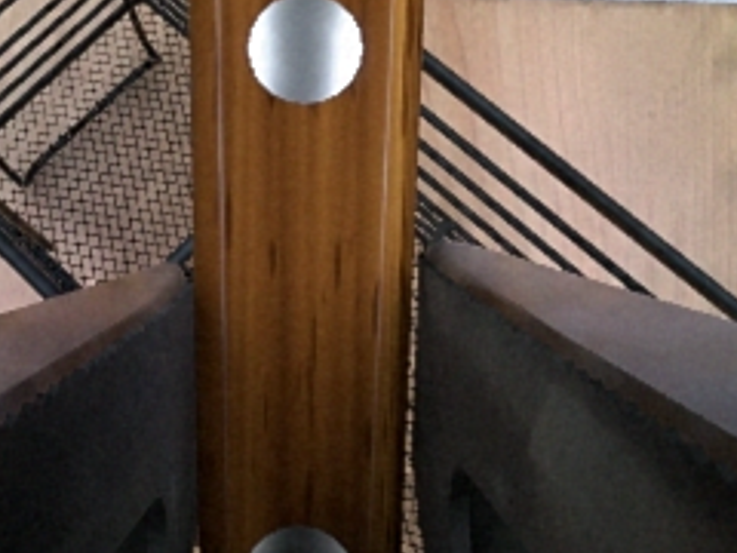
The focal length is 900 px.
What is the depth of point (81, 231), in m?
0.296
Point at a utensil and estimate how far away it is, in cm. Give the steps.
Position in the image: (336, 50)
Opposite edges: (190, 172), (416, 172)
Apparent size = 416 - 190 = 226 px
True size ≈ 1.5 cm
Distance = focal length * true size / apparent size = 900 * 1.5 / 226 = 6.0 cm
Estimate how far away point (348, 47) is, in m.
0.058
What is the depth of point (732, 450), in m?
0.021
